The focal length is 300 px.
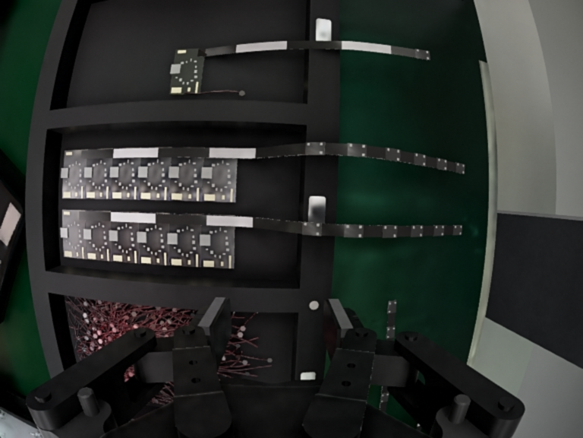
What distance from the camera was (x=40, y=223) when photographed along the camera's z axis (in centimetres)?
16.1

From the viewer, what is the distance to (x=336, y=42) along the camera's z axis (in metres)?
0.170

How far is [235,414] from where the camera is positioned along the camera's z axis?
63 mm

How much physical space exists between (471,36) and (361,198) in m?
0.202

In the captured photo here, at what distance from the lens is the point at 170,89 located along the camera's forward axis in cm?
18.3

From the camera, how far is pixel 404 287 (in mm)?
225

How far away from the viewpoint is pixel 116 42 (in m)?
0.176

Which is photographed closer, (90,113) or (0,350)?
(90,113)

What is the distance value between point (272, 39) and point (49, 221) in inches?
8.25

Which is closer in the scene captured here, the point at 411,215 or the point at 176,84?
the point at 176,84

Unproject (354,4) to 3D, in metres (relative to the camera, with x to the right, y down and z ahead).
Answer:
(0.053, -0.179, 0.203)

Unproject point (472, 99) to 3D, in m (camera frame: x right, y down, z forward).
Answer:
(0.161, -0.106, 0.221)

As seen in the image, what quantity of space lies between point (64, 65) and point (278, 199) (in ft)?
0.640

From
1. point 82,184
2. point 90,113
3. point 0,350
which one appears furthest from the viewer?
point 0,350

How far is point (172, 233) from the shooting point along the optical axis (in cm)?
19.1

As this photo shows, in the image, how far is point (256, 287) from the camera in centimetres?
18.1

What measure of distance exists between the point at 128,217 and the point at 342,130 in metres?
0.163
